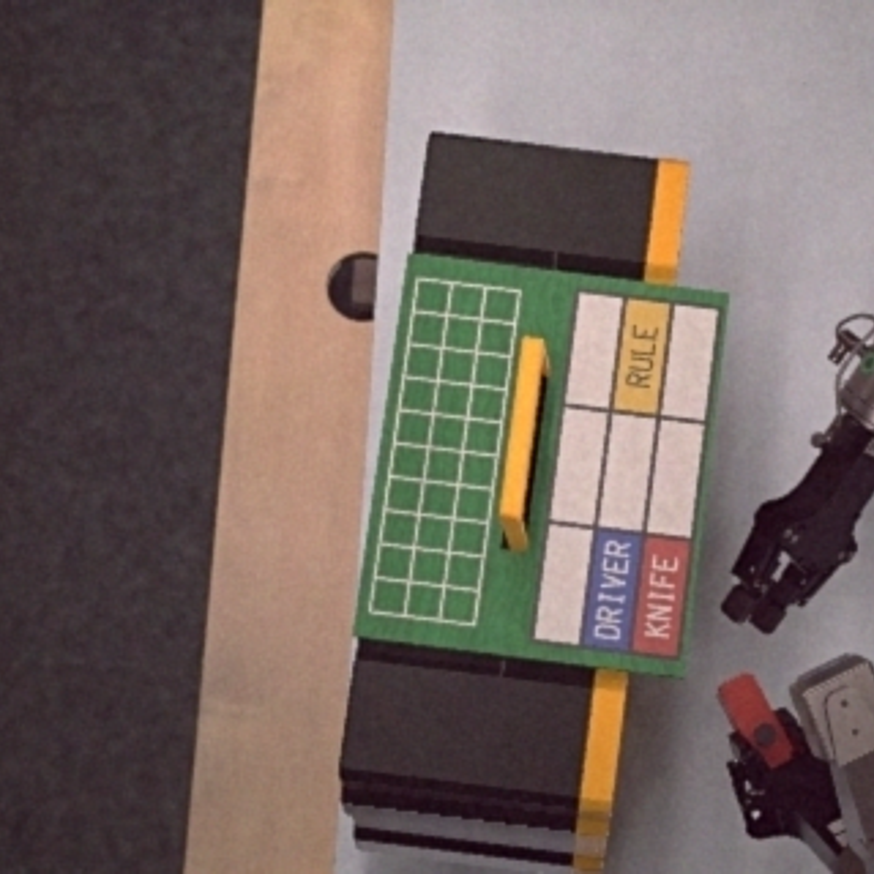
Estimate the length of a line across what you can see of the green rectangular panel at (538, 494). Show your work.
Physical size ≈ 22.9 cm
Edge pixels: (518, 657), (566, 273)
Size in the image = √((566 − 518)² + (657 − 273)²) = 387 px
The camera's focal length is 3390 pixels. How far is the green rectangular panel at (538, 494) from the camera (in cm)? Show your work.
Distance = focal length × physical size ÷ size in the image = 3390 × 22.9 ÷ 387 = 200.6 cm
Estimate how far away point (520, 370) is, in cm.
189.4
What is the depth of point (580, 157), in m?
2.01
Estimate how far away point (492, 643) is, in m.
1.93
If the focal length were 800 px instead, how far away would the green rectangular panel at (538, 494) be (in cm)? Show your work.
Distance = focal length × physical size ÷ size in the image = 800 × 22.9 ÷ 387 = 47.3 cm
